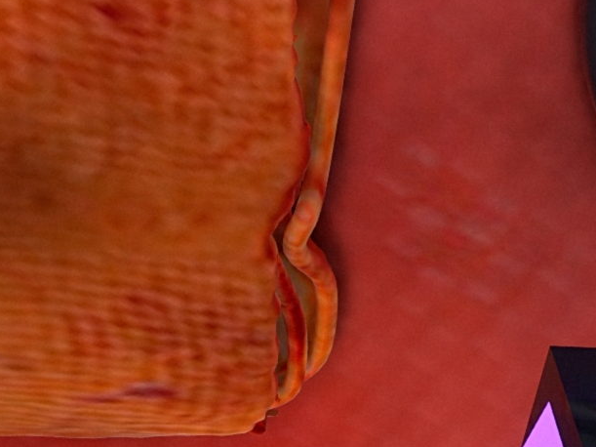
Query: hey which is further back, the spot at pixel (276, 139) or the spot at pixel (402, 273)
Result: the spot at pixel (402, 273)
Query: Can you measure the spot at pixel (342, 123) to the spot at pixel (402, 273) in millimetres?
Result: 27 mm
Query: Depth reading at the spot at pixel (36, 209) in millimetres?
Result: 135 mm
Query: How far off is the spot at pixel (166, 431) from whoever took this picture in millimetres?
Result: 161 mm
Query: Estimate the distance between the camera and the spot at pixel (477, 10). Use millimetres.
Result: 144 mm
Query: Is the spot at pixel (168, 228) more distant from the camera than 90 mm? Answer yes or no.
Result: yes
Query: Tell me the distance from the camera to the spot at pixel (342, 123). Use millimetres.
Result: 152 mm
